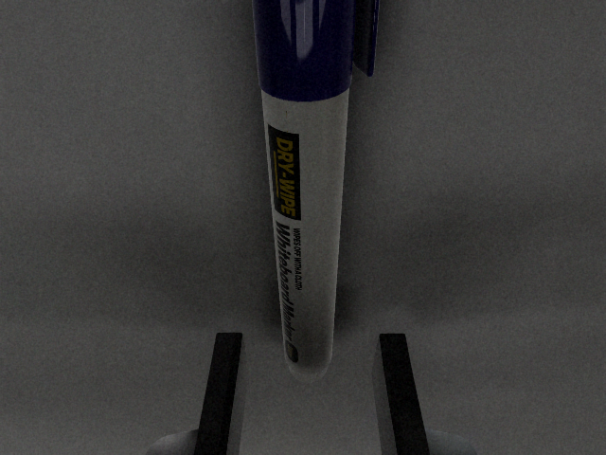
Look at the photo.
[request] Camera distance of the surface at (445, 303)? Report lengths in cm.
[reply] 12.7 centimetres
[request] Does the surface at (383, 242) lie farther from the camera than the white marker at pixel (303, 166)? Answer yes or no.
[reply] yes
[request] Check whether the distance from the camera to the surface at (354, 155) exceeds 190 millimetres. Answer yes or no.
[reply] no
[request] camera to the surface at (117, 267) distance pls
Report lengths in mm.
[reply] 115 millimetres
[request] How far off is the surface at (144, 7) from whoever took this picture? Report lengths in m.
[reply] 0.071 metres
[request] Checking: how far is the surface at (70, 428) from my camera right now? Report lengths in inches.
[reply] 7.3 inches
